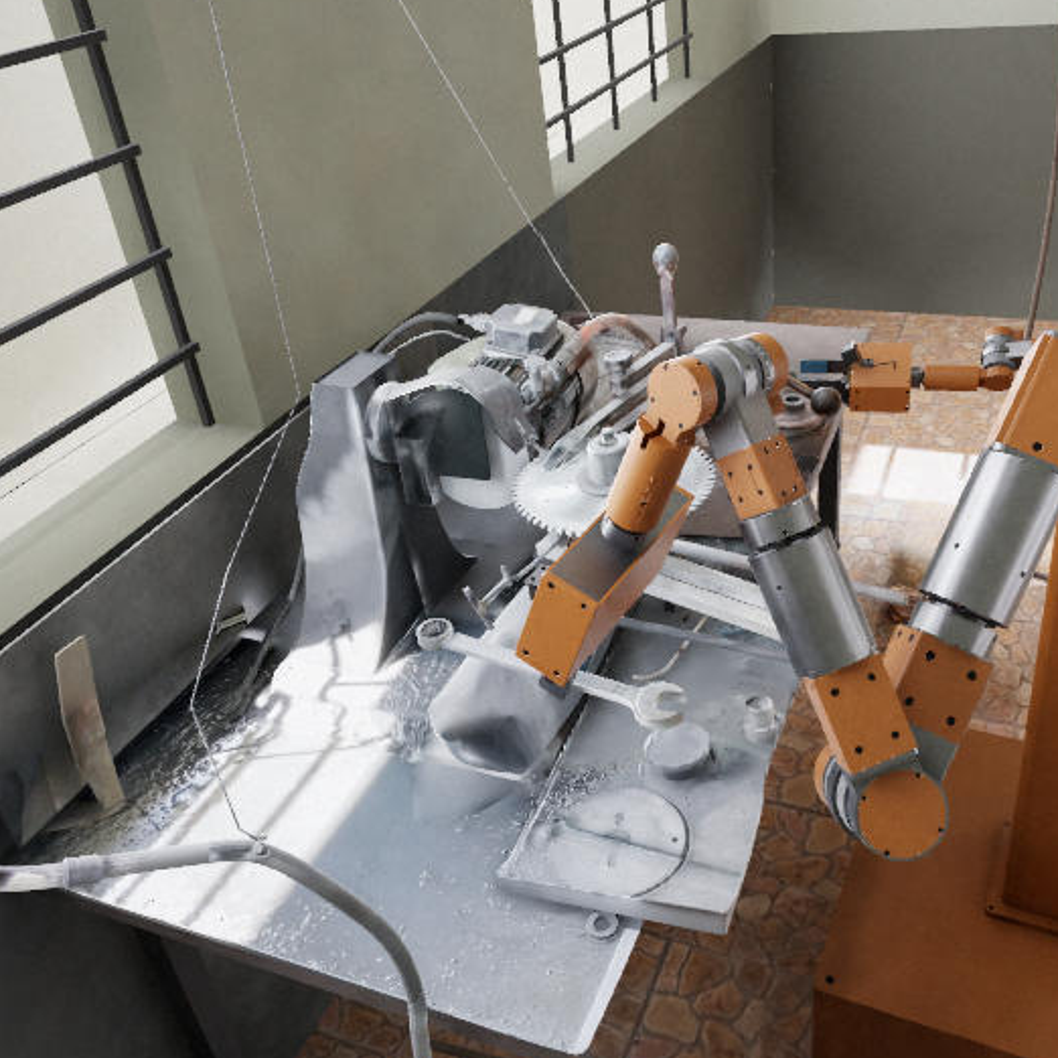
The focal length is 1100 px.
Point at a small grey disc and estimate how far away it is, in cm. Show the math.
Location: (692, 742)
Endpoints: (645, 750), (709, 750)
Apparent size = 709 - 645 = 64 px
Real size: about 6.7 cm
Distance = focal length * real size / apparent size = 1100 * 6.7 / 64 = 115.2 cm
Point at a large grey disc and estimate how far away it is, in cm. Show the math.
Location: (651, 832)
Endpoints: (553, 830), (686, 851)
Apparent size = sqrt((686 - 553)^2 + (851 - 830)^2) = 135 px
Real size: about 13.8 cm
Distance = focal length * real size / apparent size = 1100 * 13.8 / 135 = 112.4 cm
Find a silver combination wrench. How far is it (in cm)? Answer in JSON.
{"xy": [647, 706], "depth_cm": 85.5}
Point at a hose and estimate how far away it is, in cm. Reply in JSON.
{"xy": [134, 860], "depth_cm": 75.0}
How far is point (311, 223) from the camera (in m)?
1.528
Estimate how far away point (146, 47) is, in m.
1.243
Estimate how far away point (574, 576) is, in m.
0.746
